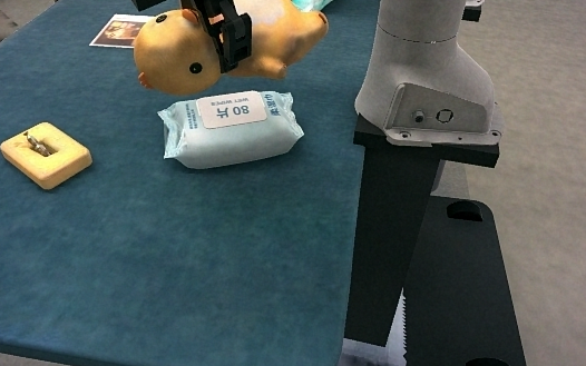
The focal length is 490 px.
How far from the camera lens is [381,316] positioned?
102.4 cm

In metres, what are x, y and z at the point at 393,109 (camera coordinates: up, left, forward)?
(0.103, -0.141, 0.685)

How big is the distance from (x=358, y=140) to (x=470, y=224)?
0.991m

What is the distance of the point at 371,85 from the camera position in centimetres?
71.2

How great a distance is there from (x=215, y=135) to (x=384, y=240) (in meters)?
0.378

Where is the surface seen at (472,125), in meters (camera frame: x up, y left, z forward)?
(0.082, -0.256, 0.697)

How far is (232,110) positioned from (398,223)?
1.130 ft

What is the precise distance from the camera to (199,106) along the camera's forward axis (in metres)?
0.699

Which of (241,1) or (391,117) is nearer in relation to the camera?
(241,1)

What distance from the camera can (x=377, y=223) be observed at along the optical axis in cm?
84.7

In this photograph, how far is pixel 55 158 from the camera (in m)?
0.649

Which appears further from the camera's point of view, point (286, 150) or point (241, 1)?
point (286, 150)

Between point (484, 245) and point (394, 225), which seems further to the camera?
point (484, 245)

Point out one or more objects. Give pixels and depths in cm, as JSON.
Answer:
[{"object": "yellow plush toy", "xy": [167, 51], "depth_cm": 48.7}, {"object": "yellow box", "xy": [45, 169], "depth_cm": 63.3}, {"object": "light blue pack", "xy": [208, 142], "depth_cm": 65.6}]

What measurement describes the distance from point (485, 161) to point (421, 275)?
2.590 ft

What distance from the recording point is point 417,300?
1356 millimetres

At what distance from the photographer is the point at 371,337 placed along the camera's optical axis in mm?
1085

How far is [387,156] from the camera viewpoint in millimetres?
747
